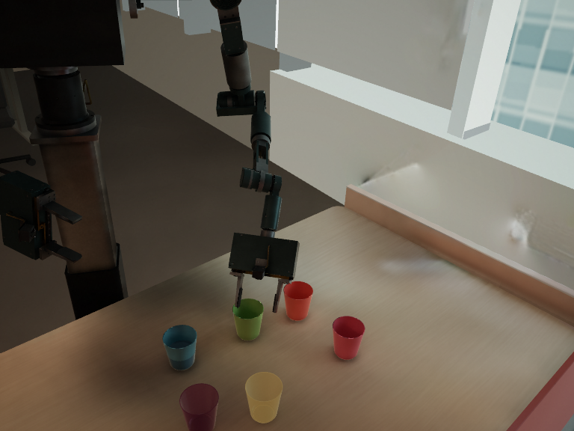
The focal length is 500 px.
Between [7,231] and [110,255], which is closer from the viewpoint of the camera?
[7,231]

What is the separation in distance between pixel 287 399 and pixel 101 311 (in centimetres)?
56.1

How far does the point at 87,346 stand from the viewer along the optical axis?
3.979 feet

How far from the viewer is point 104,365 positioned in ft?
3.812

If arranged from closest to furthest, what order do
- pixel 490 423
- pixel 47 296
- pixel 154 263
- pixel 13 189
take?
pixel 13 189, pixel 490 423, pixel 47 296, pixel 154 263

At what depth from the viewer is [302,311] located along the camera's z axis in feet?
4.230

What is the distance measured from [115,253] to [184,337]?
39.0 centimetres

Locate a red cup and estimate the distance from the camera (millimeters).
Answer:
(300, 302), 1266 millimeters

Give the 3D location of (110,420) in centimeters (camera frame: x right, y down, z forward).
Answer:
(-36.6, 42.5, 103.6)

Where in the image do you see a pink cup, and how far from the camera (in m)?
(344,328), 1.227 m

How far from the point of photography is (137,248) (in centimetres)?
288.0

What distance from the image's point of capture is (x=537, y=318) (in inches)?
53.27

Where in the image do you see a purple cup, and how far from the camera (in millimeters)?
[193, 406], 1039 millimeters

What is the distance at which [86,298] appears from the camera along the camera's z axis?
1396 millimetres

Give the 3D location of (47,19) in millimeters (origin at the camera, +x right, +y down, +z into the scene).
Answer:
(-494, -403, 1029)

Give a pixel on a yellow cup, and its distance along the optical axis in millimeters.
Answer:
(268, 384), 1065 millimeters

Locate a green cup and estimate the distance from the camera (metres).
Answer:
(249, 322), 1.200 metres

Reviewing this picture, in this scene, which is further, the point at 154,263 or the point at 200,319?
the point at 154,263

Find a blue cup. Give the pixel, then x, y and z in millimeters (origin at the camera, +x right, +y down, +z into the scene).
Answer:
[182,353], at (-233, 308, 1115)

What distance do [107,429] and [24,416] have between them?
0.182m

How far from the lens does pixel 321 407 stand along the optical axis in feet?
3.545

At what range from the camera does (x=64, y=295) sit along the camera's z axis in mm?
2496

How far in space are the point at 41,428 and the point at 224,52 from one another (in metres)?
0.930
